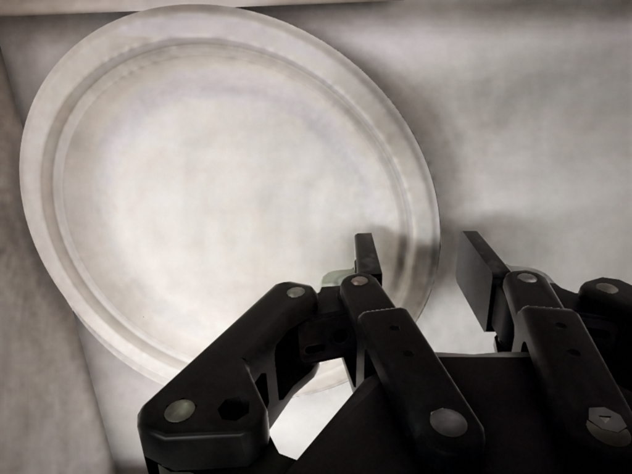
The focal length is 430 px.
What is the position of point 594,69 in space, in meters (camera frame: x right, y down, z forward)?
(0.112, -0.067, 0.174)

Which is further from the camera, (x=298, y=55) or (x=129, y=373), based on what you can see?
(x=129, y=373)

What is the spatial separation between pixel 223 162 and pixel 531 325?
0.433ft

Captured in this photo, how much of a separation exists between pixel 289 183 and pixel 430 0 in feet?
0.300

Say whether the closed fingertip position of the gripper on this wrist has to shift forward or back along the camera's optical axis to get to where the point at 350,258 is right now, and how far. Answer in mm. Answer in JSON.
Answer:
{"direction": "forward", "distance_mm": 23}

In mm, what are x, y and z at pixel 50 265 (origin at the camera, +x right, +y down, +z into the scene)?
(-122, 13, 198)

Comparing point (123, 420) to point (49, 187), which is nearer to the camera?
point (49, 187)

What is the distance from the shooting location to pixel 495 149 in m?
0.189

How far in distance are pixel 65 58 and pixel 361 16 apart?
113 mm

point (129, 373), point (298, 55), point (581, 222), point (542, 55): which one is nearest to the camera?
point (298, 55)

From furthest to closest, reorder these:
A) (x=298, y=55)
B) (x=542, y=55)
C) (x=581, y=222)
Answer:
1. (x=581, y=222)
2. (x=542, y=55)
3. (x=298, y=55)

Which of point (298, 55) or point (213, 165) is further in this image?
point (213, 165)

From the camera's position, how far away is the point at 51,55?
0.194 metres

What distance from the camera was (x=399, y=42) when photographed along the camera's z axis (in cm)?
17.7

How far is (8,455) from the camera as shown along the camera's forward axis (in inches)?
8.02

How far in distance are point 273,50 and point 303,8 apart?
47mm

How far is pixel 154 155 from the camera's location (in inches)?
7.28

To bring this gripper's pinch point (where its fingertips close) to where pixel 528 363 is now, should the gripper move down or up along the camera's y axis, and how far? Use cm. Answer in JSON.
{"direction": "down", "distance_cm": 2.1}

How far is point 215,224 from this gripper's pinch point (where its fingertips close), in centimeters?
8.9

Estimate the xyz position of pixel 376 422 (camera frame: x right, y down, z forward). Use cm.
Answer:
(1.1, 3.4, 8.0)

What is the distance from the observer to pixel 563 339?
0.090 metres

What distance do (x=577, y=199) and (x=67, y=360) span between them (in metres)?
0.276

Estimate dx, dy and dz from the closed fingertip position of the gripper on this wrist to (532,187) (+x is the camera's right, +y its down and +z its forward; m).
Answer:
(0.059, -0.029, 0.023)

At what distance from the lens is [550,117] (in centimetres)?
18.2

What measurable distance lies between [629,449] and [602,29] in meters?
0.165

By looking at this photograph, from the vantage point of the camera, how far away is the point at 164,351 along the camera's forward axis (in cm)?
22.0

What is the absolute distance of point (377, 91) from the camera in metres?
0.144
